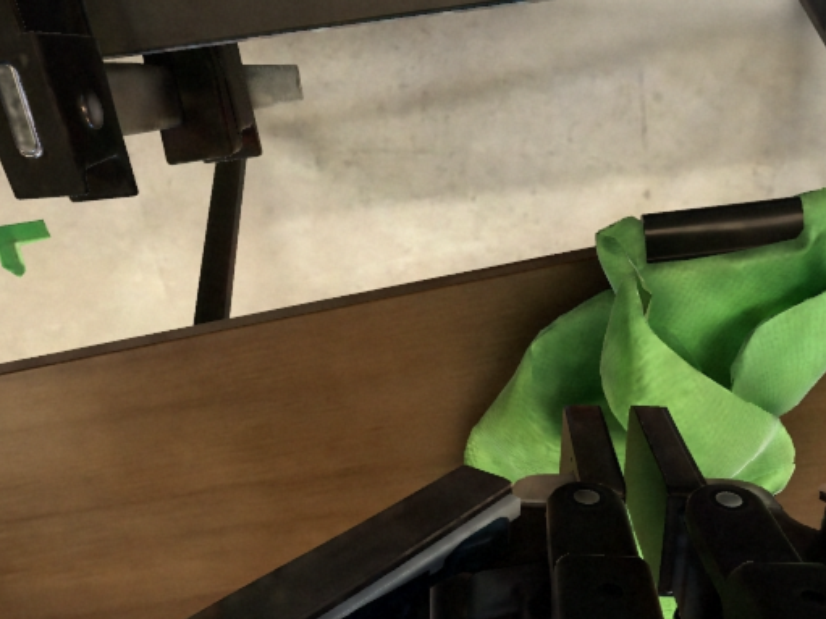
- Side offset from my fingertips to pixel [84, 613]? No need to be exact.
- 19 centimeters to the left
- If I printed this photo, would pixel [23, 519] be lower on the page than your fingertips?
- yes
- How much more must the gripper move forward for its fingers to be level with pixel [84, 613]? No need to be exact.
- 12 centimeters
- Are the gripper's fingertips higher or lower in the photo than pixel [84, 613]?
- higher
